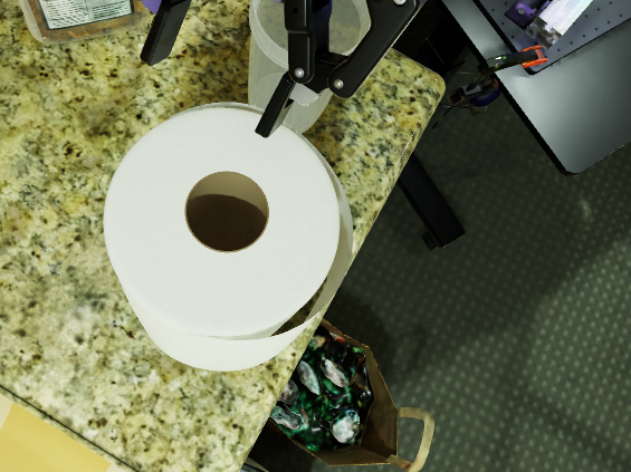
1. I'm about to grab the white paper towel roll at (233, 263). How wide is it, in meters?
0.137 metres
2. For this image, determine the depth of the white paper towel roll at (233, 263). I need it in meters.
0.388 metres
